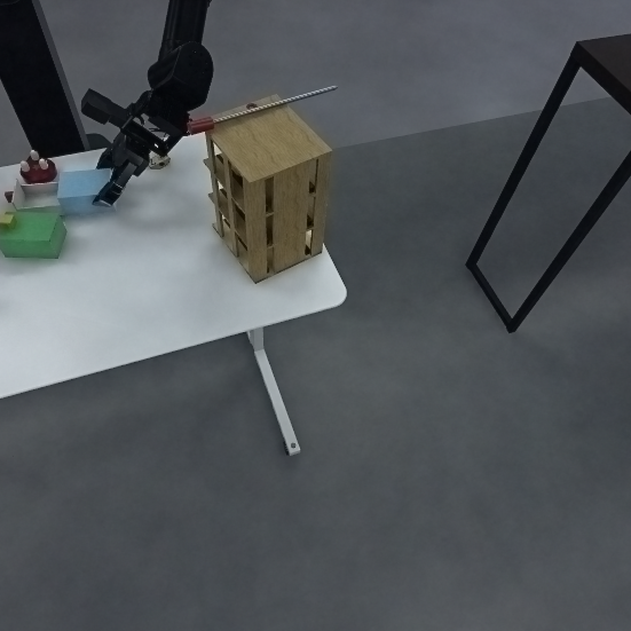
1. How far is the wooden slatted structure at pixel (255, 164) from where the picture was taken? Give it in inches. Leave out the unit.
34.8
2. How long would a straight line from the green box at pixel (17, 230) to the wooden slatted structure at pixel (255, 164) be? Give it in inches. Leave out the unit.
20.2
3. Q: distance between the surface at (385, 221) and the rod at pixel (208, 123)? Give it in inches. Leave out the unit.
57.4
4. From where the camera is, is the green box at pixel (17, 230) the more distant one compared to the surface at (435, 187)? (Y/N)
N.
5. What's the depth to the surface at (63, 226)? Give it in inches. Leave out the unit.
43.3
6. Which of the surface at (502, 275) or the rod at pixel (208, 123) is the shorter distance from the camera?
rod at pixel (208, 123)
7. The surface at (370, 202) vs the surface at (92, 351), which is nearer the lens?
surface at (92, 351)
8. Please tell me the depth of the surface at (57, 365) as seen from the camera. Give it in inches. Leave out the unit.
37.2
